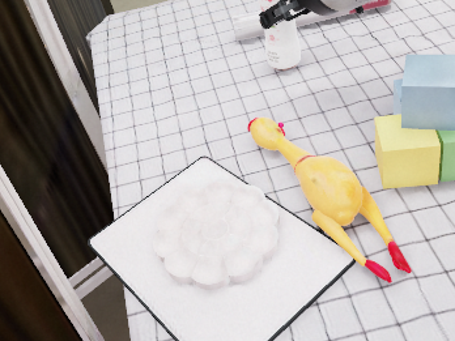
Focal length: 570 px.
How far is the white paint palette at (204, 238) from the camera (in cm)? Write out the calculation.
Physical size: about 17.5 cm
Endpoints: (155, 254), (279, 215)
Size in pixels = sqrt((279 - 155)^2 + (254 - 215)^2) = 130 px
Depth = focal length * physical size / size in pixels = 570 * 17.5 / 130 = 76.7 cm
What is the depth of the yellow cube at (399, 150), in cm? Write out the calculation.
Physical size: about 9.0 cm
Endpoints: (375, 153), (440, 147)
Size in pixels = sqrt((440 - 375)^2 + (153 - 147)^2) = 65 px
Depth = focal length * physical size / size in pixels = 570 * 9.0 / 65 = 78.9 cm
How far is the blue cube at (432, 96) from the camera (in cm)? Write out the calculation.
Physical size: about 9.7 cm
Endpoints: (432, 54), (432, 129)
Size in pixels = 129 - 54 = 75 px
Depth = focal length * physical size / size in pixels = 570 * 9.7 / 75 = 73.7 cm
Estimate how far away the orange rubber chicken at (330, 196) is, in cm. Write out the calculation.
Physical size: about 6.7 cm
Endpoints: (315, 209), (355, 176)
Size in pixels = sqrt((355 - 315)^2 + (209 - 176)^2) = 52 px
Depth = focal length * physical size / size in pixels = 570 * 6.7 / 52 = 73.4 cm
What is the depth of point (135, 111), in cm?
105.3
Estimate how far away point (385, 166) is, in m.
0.75
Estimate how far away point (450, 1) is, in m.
1.09
